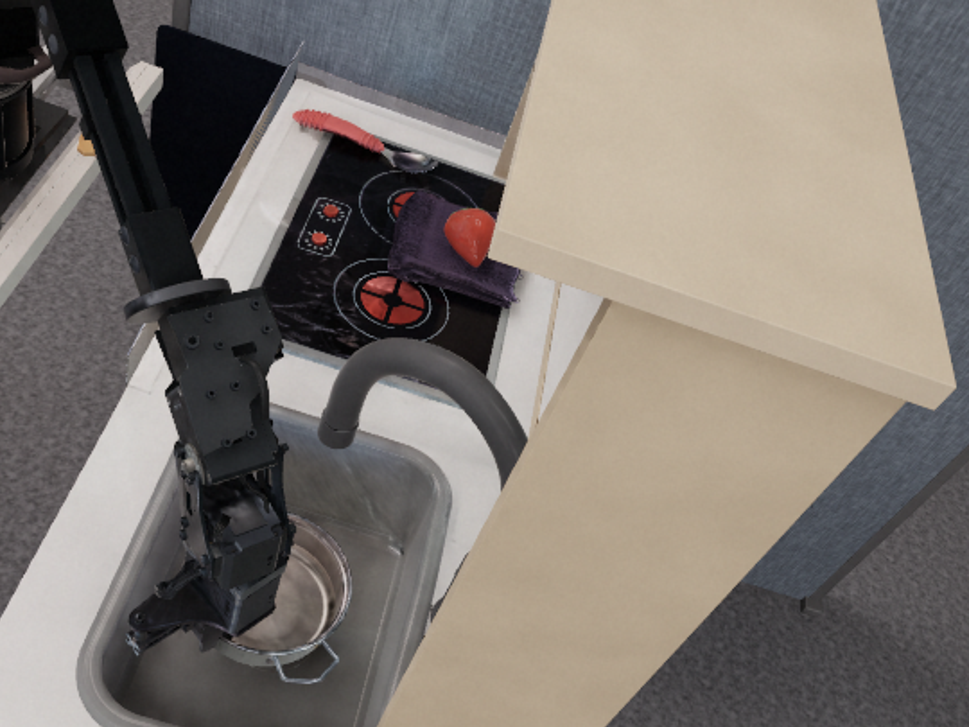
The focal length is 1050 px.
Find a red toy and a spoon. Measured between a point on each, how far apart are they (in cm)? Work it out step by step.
Red toy: at (471, 234), depth ≈ 83.3 cm
Spoon: at (366, 140), depth ≈ 91.8 cm
Gap across the image ≈ 13.3 cm
Depth gap = 91.8 - 83.3 = 8.5 cm
Straight-line distance = √(gap across the image² + depth gap²) = √(13.3² + 8.5²) = 15.8 cm
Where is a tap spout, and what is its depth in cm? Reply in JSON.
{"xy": [506, 437], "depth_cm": 53.4}
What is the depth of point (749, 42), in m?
0.325
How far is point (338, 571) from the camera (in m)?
0.662
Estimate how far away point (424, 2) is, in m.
0.986
